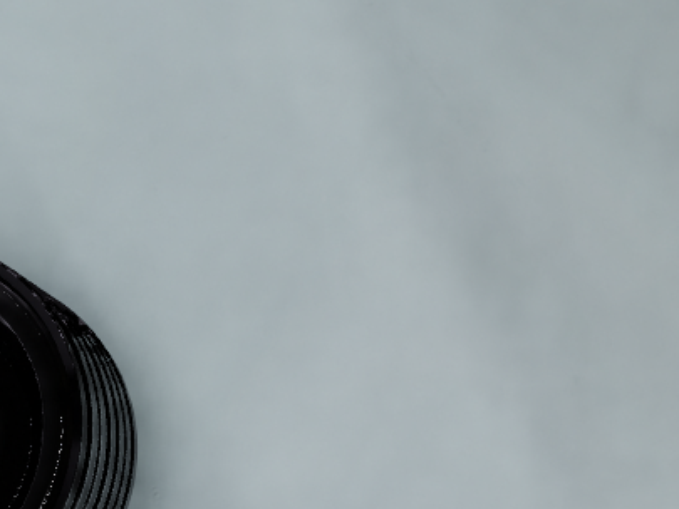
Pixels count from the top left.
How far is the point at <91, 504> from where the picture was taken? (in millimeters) About 346 millimetres
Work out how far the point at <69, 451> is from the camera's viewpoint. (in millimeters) About 334 millimetres
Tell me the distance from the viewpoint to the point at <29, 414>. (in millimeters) About 349 millimetres
